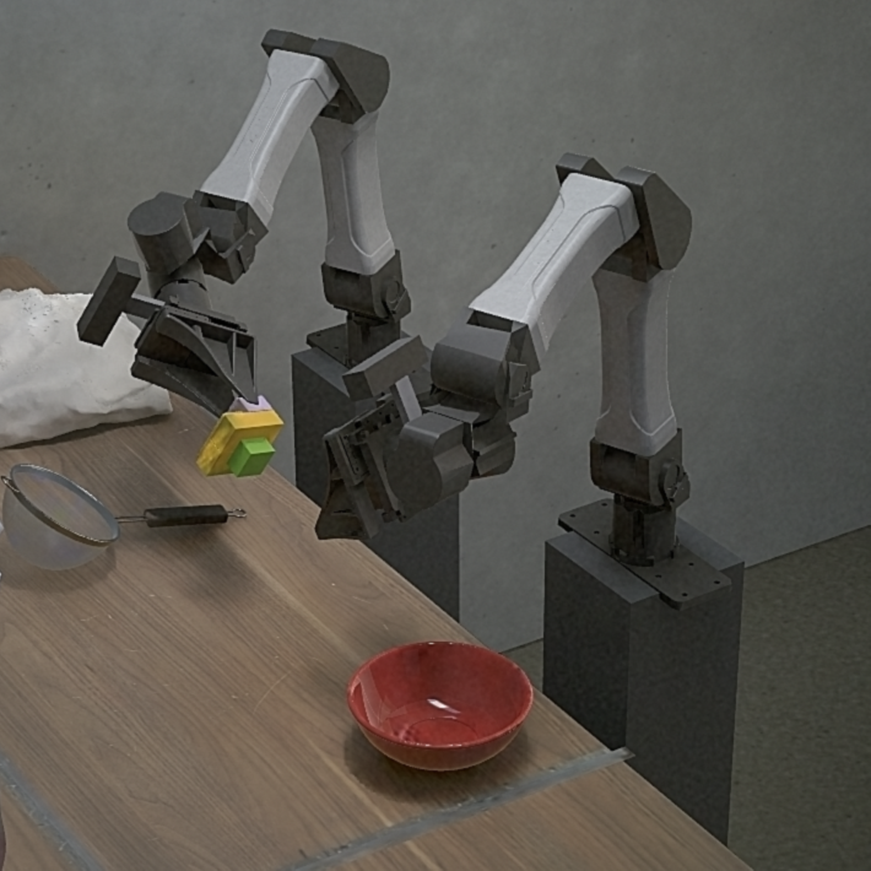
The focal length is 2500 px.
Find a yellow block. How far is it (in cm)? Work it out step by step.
Location: (244, 445)
Opposite edges: (240, 411), (240, 477)
Span in pixels = 477 − 411 = 66 px
Real span ≈ 6.3 cm
Distance = focal length × real span ÷ span in pixels = 2500 × 6.3 ÷ 66 = 238.6 cm
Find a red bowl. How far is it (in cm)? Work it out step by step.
Location: (460, 698)
Opposite edges: (348, 706), (532, 706)
Span in pixels = 532 − 348 = 184 px
Real span ≈ 15.9 cm
Distance = focal length × real span ÷ span in pixels = 2500 × 15.9 ÷ 184 = 216.0 cm
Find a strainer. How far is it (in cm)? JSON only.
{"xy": [75, 520], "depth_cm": 254.6}
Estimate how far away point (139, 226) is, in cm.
244.1
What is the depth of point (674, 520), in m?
2.460
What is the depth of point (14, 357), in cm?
275.6
